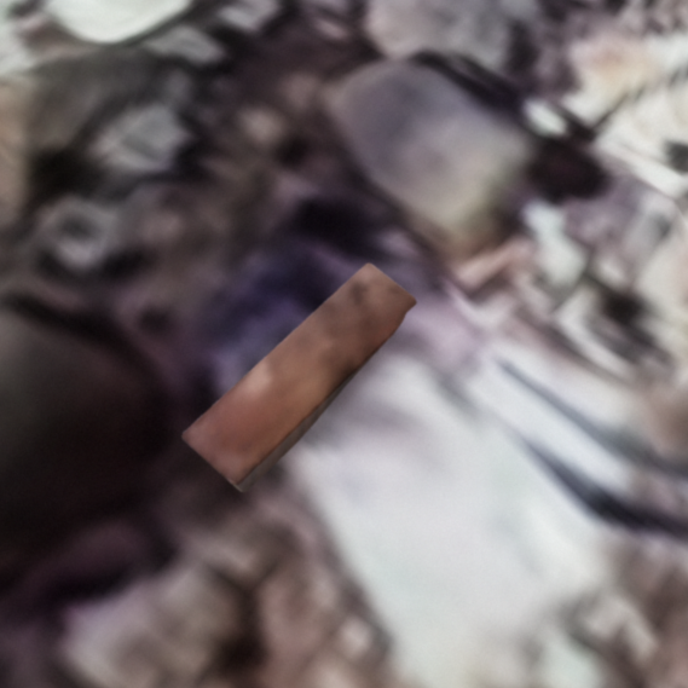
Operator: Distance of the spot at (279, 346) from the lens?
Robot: 0.162m.
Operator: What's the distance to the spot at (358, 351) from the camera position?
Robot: 0.162m.
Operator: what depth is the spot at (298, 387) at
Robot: 0.159m.
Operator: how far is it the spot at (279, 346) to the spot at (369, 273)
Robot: 0.024m.
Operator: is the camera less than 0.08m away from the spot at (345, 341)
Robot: No.
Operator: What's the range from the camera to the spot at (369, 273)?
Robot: 0.168m.
